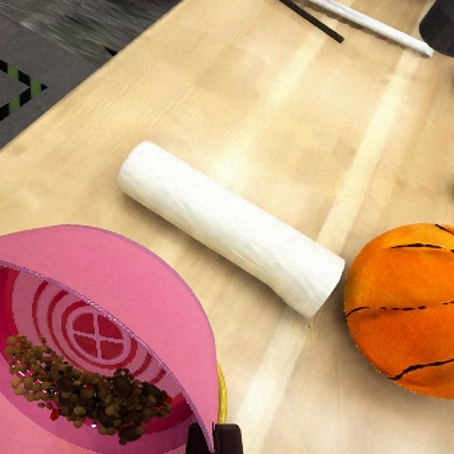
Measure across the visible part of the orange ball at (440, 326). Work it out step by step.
True size ≈ 12.4 cm
Opposite edges: (440, 224), (440, 397)
Apparent size = 397 - 224 = 173 px
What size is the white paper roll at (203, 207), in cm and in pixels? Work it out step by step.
True size ≈ 20.2 cm
Opposite edges: (126, 156), (331, 292)
Apparent size = √((331 - 126)² + (292 - 156)²) = 246 px
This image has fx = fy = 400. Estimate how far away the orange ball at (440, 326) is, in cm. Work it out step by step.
Distance from the camera = focal length × true size / apparent size = 400 × 12.4 / 173 = 28.7 cm
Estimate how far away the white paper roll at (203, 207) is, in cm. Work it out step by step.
Distance from the camera = focal length × true size / apparent size = 400 × 20.2 / 246 = 32.8 cm
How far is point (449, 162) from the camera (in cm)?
48.8
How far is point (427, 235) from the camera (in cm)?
29.9
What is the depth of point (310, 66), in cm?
53.4
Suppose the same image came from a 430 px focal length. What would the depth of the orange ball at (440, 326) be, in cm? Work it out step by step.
Distance from the camera = focal length × true size / apparent size = 430 × 12.4 / 173 = 30.8 cm
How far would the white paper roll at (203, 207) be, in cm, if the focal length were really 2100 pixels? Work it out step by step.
Distance from the camera = focal length × true size / apparent size = 2100 × 20.2 / 246 = 172.4 cm
